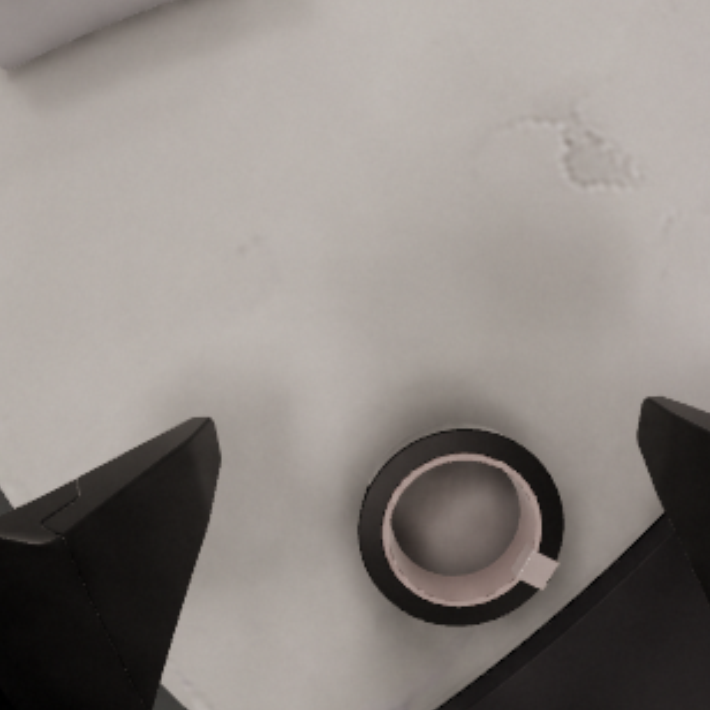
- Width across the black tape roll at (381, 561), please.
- A gripper closing on the black tape roll at (381, 561) needs an opening of about 5.4cm.
